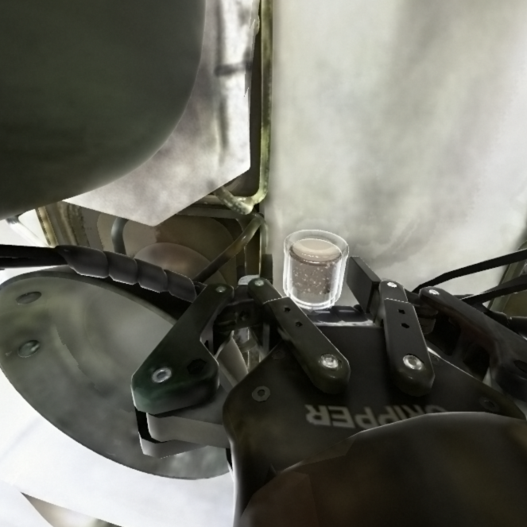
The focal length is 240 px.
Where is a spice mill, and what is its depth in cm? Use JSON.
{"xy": [303, 282], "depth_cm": 14.9}
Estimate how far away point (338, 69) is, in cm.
13.8
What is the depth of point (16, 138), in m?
0.05
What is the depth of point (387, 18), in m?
0.13
